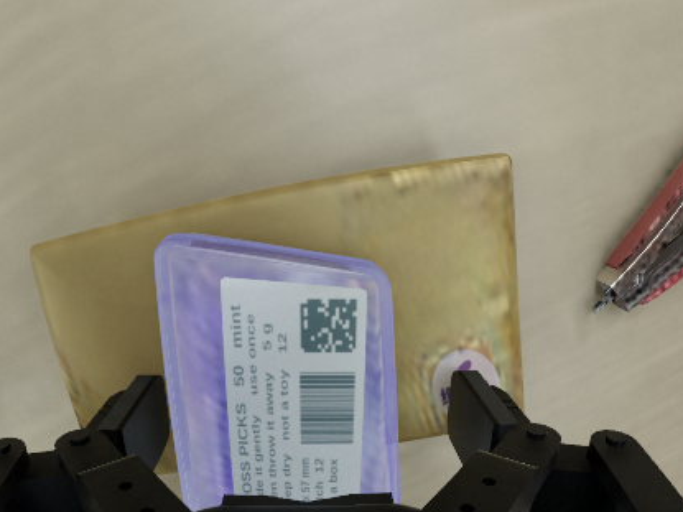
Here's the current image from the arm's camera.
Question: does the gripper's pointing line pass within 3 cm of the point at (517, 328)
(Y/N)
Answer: N

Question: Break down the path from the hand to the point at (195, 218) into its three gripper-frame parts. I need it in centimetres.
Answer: left: 3.3 cm / up: 5.3 cm / forward: 0.8 cm

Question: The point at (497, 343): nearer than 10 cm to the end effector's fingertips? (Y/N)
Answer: Y

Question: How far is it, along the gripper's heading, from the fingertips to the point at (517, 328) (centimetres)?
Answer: about 0.9 cm

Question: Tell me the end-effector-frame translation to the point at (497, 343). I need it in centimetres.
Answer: right: 6.2 cm / up: 1.4 cm / forward: 0.8 cm

